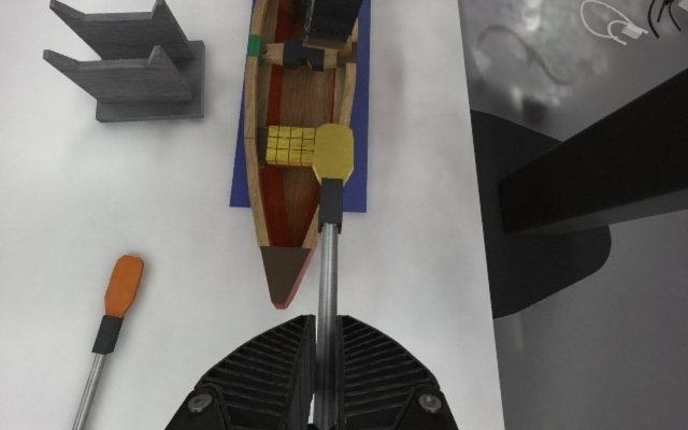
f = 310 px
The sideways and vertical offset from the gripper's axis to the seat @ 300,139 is twenty-nine millimetres left and ninety-three millimetres up.
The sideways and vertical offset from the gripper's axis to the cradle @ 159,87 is one hundred sixty-one millimetres left and one hundred forty-three millimetres up.
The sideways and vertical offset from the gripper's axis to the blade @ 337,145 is three millimetres right and eighty-two millimetres up.
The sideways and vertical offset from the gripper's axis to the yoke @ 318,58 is fifteen millimetres left and one hundred sixty-five millimetres up.
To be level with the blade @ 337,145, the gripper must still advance eighty-six millimetres.
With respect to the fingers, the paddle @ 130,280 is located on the left.
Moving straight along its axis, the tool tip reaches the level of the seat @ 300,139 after one hundred fifty-four millimetres.
